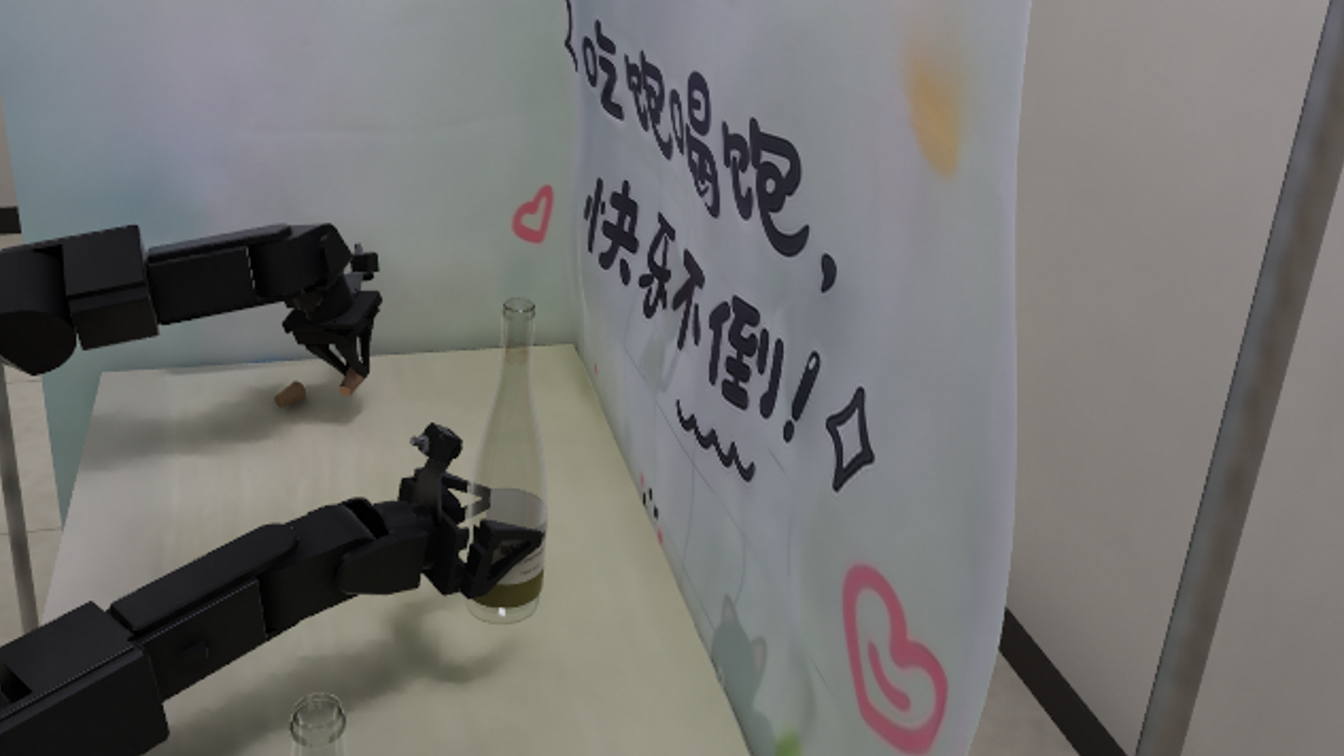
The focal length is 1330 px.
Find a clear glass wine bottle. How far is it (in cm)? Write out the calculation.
Position in the image: (508, 474)
Edges: (501, 623), (517, 297)
Size in the image = √((517 − 501)² + (623 − 297)²) = 326 px
Actual size ≈ 31.0 cm
Depth = focal length × actual size / size in the image = 1330 × 31.0 / 326 = 126.5 cm
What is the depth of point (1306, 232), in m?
0.600
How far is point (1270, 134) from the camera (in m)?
1.695
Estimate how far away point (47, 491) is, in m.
2.661
